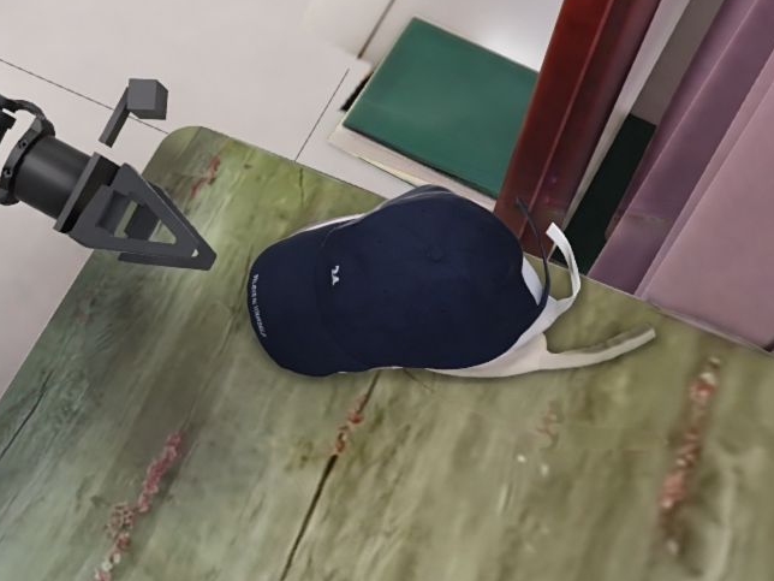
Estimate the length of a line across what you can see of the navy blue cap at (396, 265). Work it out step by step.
Real size ≈ 17.2 cm
Endpoints: (393, 199), (403, 367)
Size in pixels = √((403 − 393)² + (367 − 199)²) = 168 px
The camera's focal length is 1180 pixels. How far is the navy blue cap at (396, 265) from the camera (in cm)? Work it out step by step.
Depth = focal length × real size / size in pixels = 1180 × 17.2 / 168 = 120.8 cm
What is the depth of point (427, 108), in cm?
200.9
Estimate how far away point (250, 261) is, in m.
1.320
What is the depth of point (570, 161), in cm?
155.9
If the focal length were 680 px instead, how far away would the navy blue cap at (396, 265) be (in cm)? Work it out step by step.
Depth = focal length × real size / size in pixels = 680 × 17.2 / 168 = 69.6 cm
